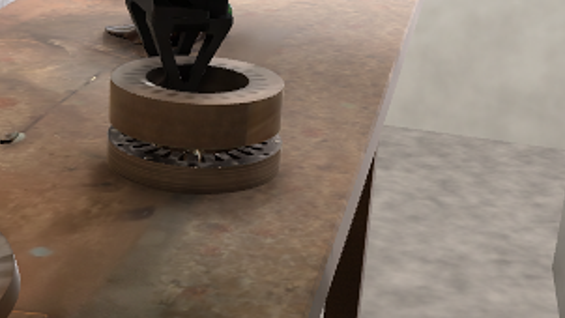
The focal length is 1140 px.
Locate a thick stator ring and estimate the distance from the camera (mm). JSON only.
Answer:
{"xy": [242, 107], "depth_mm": 846}

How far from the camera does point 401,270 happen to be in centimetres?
253.5

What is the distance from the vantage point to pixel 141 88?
85.9 centimetres

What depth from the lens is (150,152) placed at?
0.882 meters

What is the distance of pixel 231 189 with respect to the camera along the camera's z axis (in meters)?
0.868

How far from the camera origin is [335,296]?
2.003m

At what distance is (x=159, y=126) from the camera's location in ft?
2.766

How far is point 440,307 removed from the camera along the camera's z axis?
2381 millimetres

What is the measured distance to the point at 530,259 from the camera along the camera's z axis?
2.640 meters
